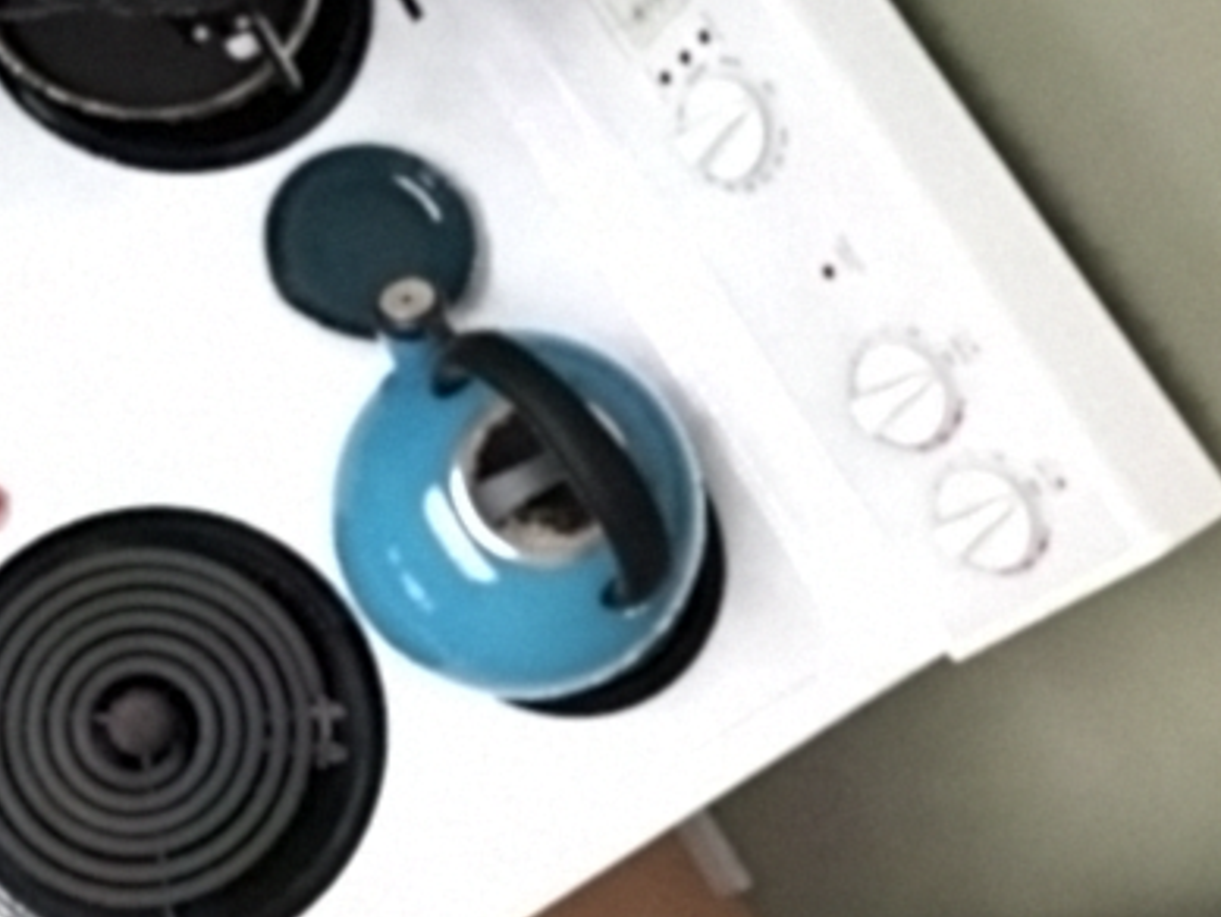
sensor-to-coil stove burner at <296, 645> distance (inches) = 39.7
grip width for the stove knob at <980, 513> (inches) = 1.9
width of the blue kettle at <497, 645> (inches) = 7.7
